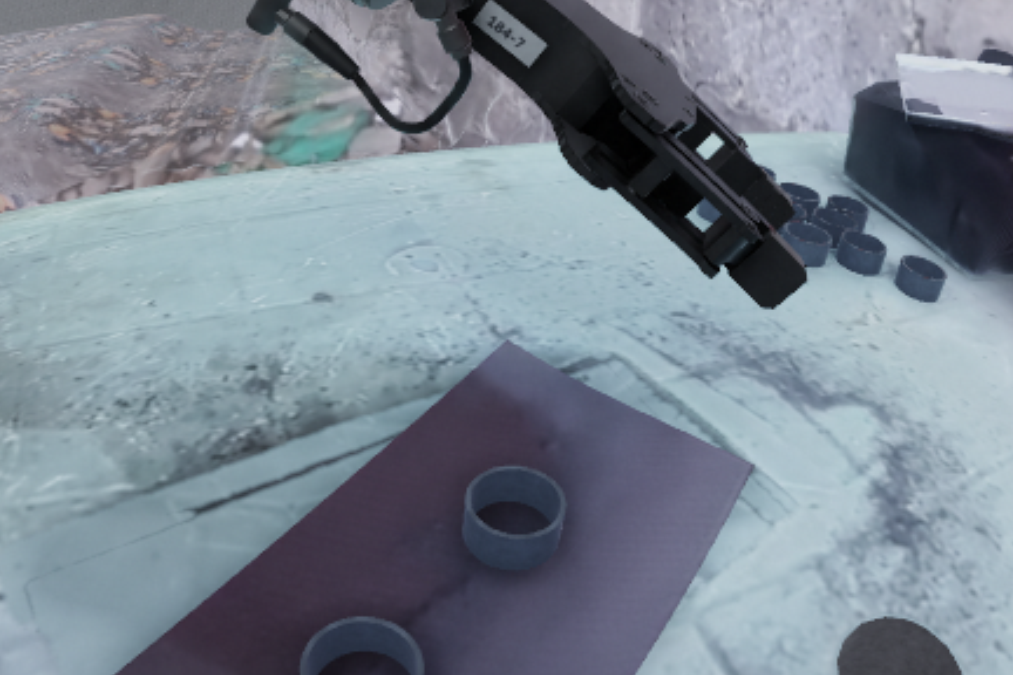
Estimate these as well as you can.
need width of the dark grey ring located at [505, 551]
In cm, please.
2.8

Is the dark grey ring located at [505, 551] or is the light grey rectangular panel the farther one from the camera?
light grey rectangular panel

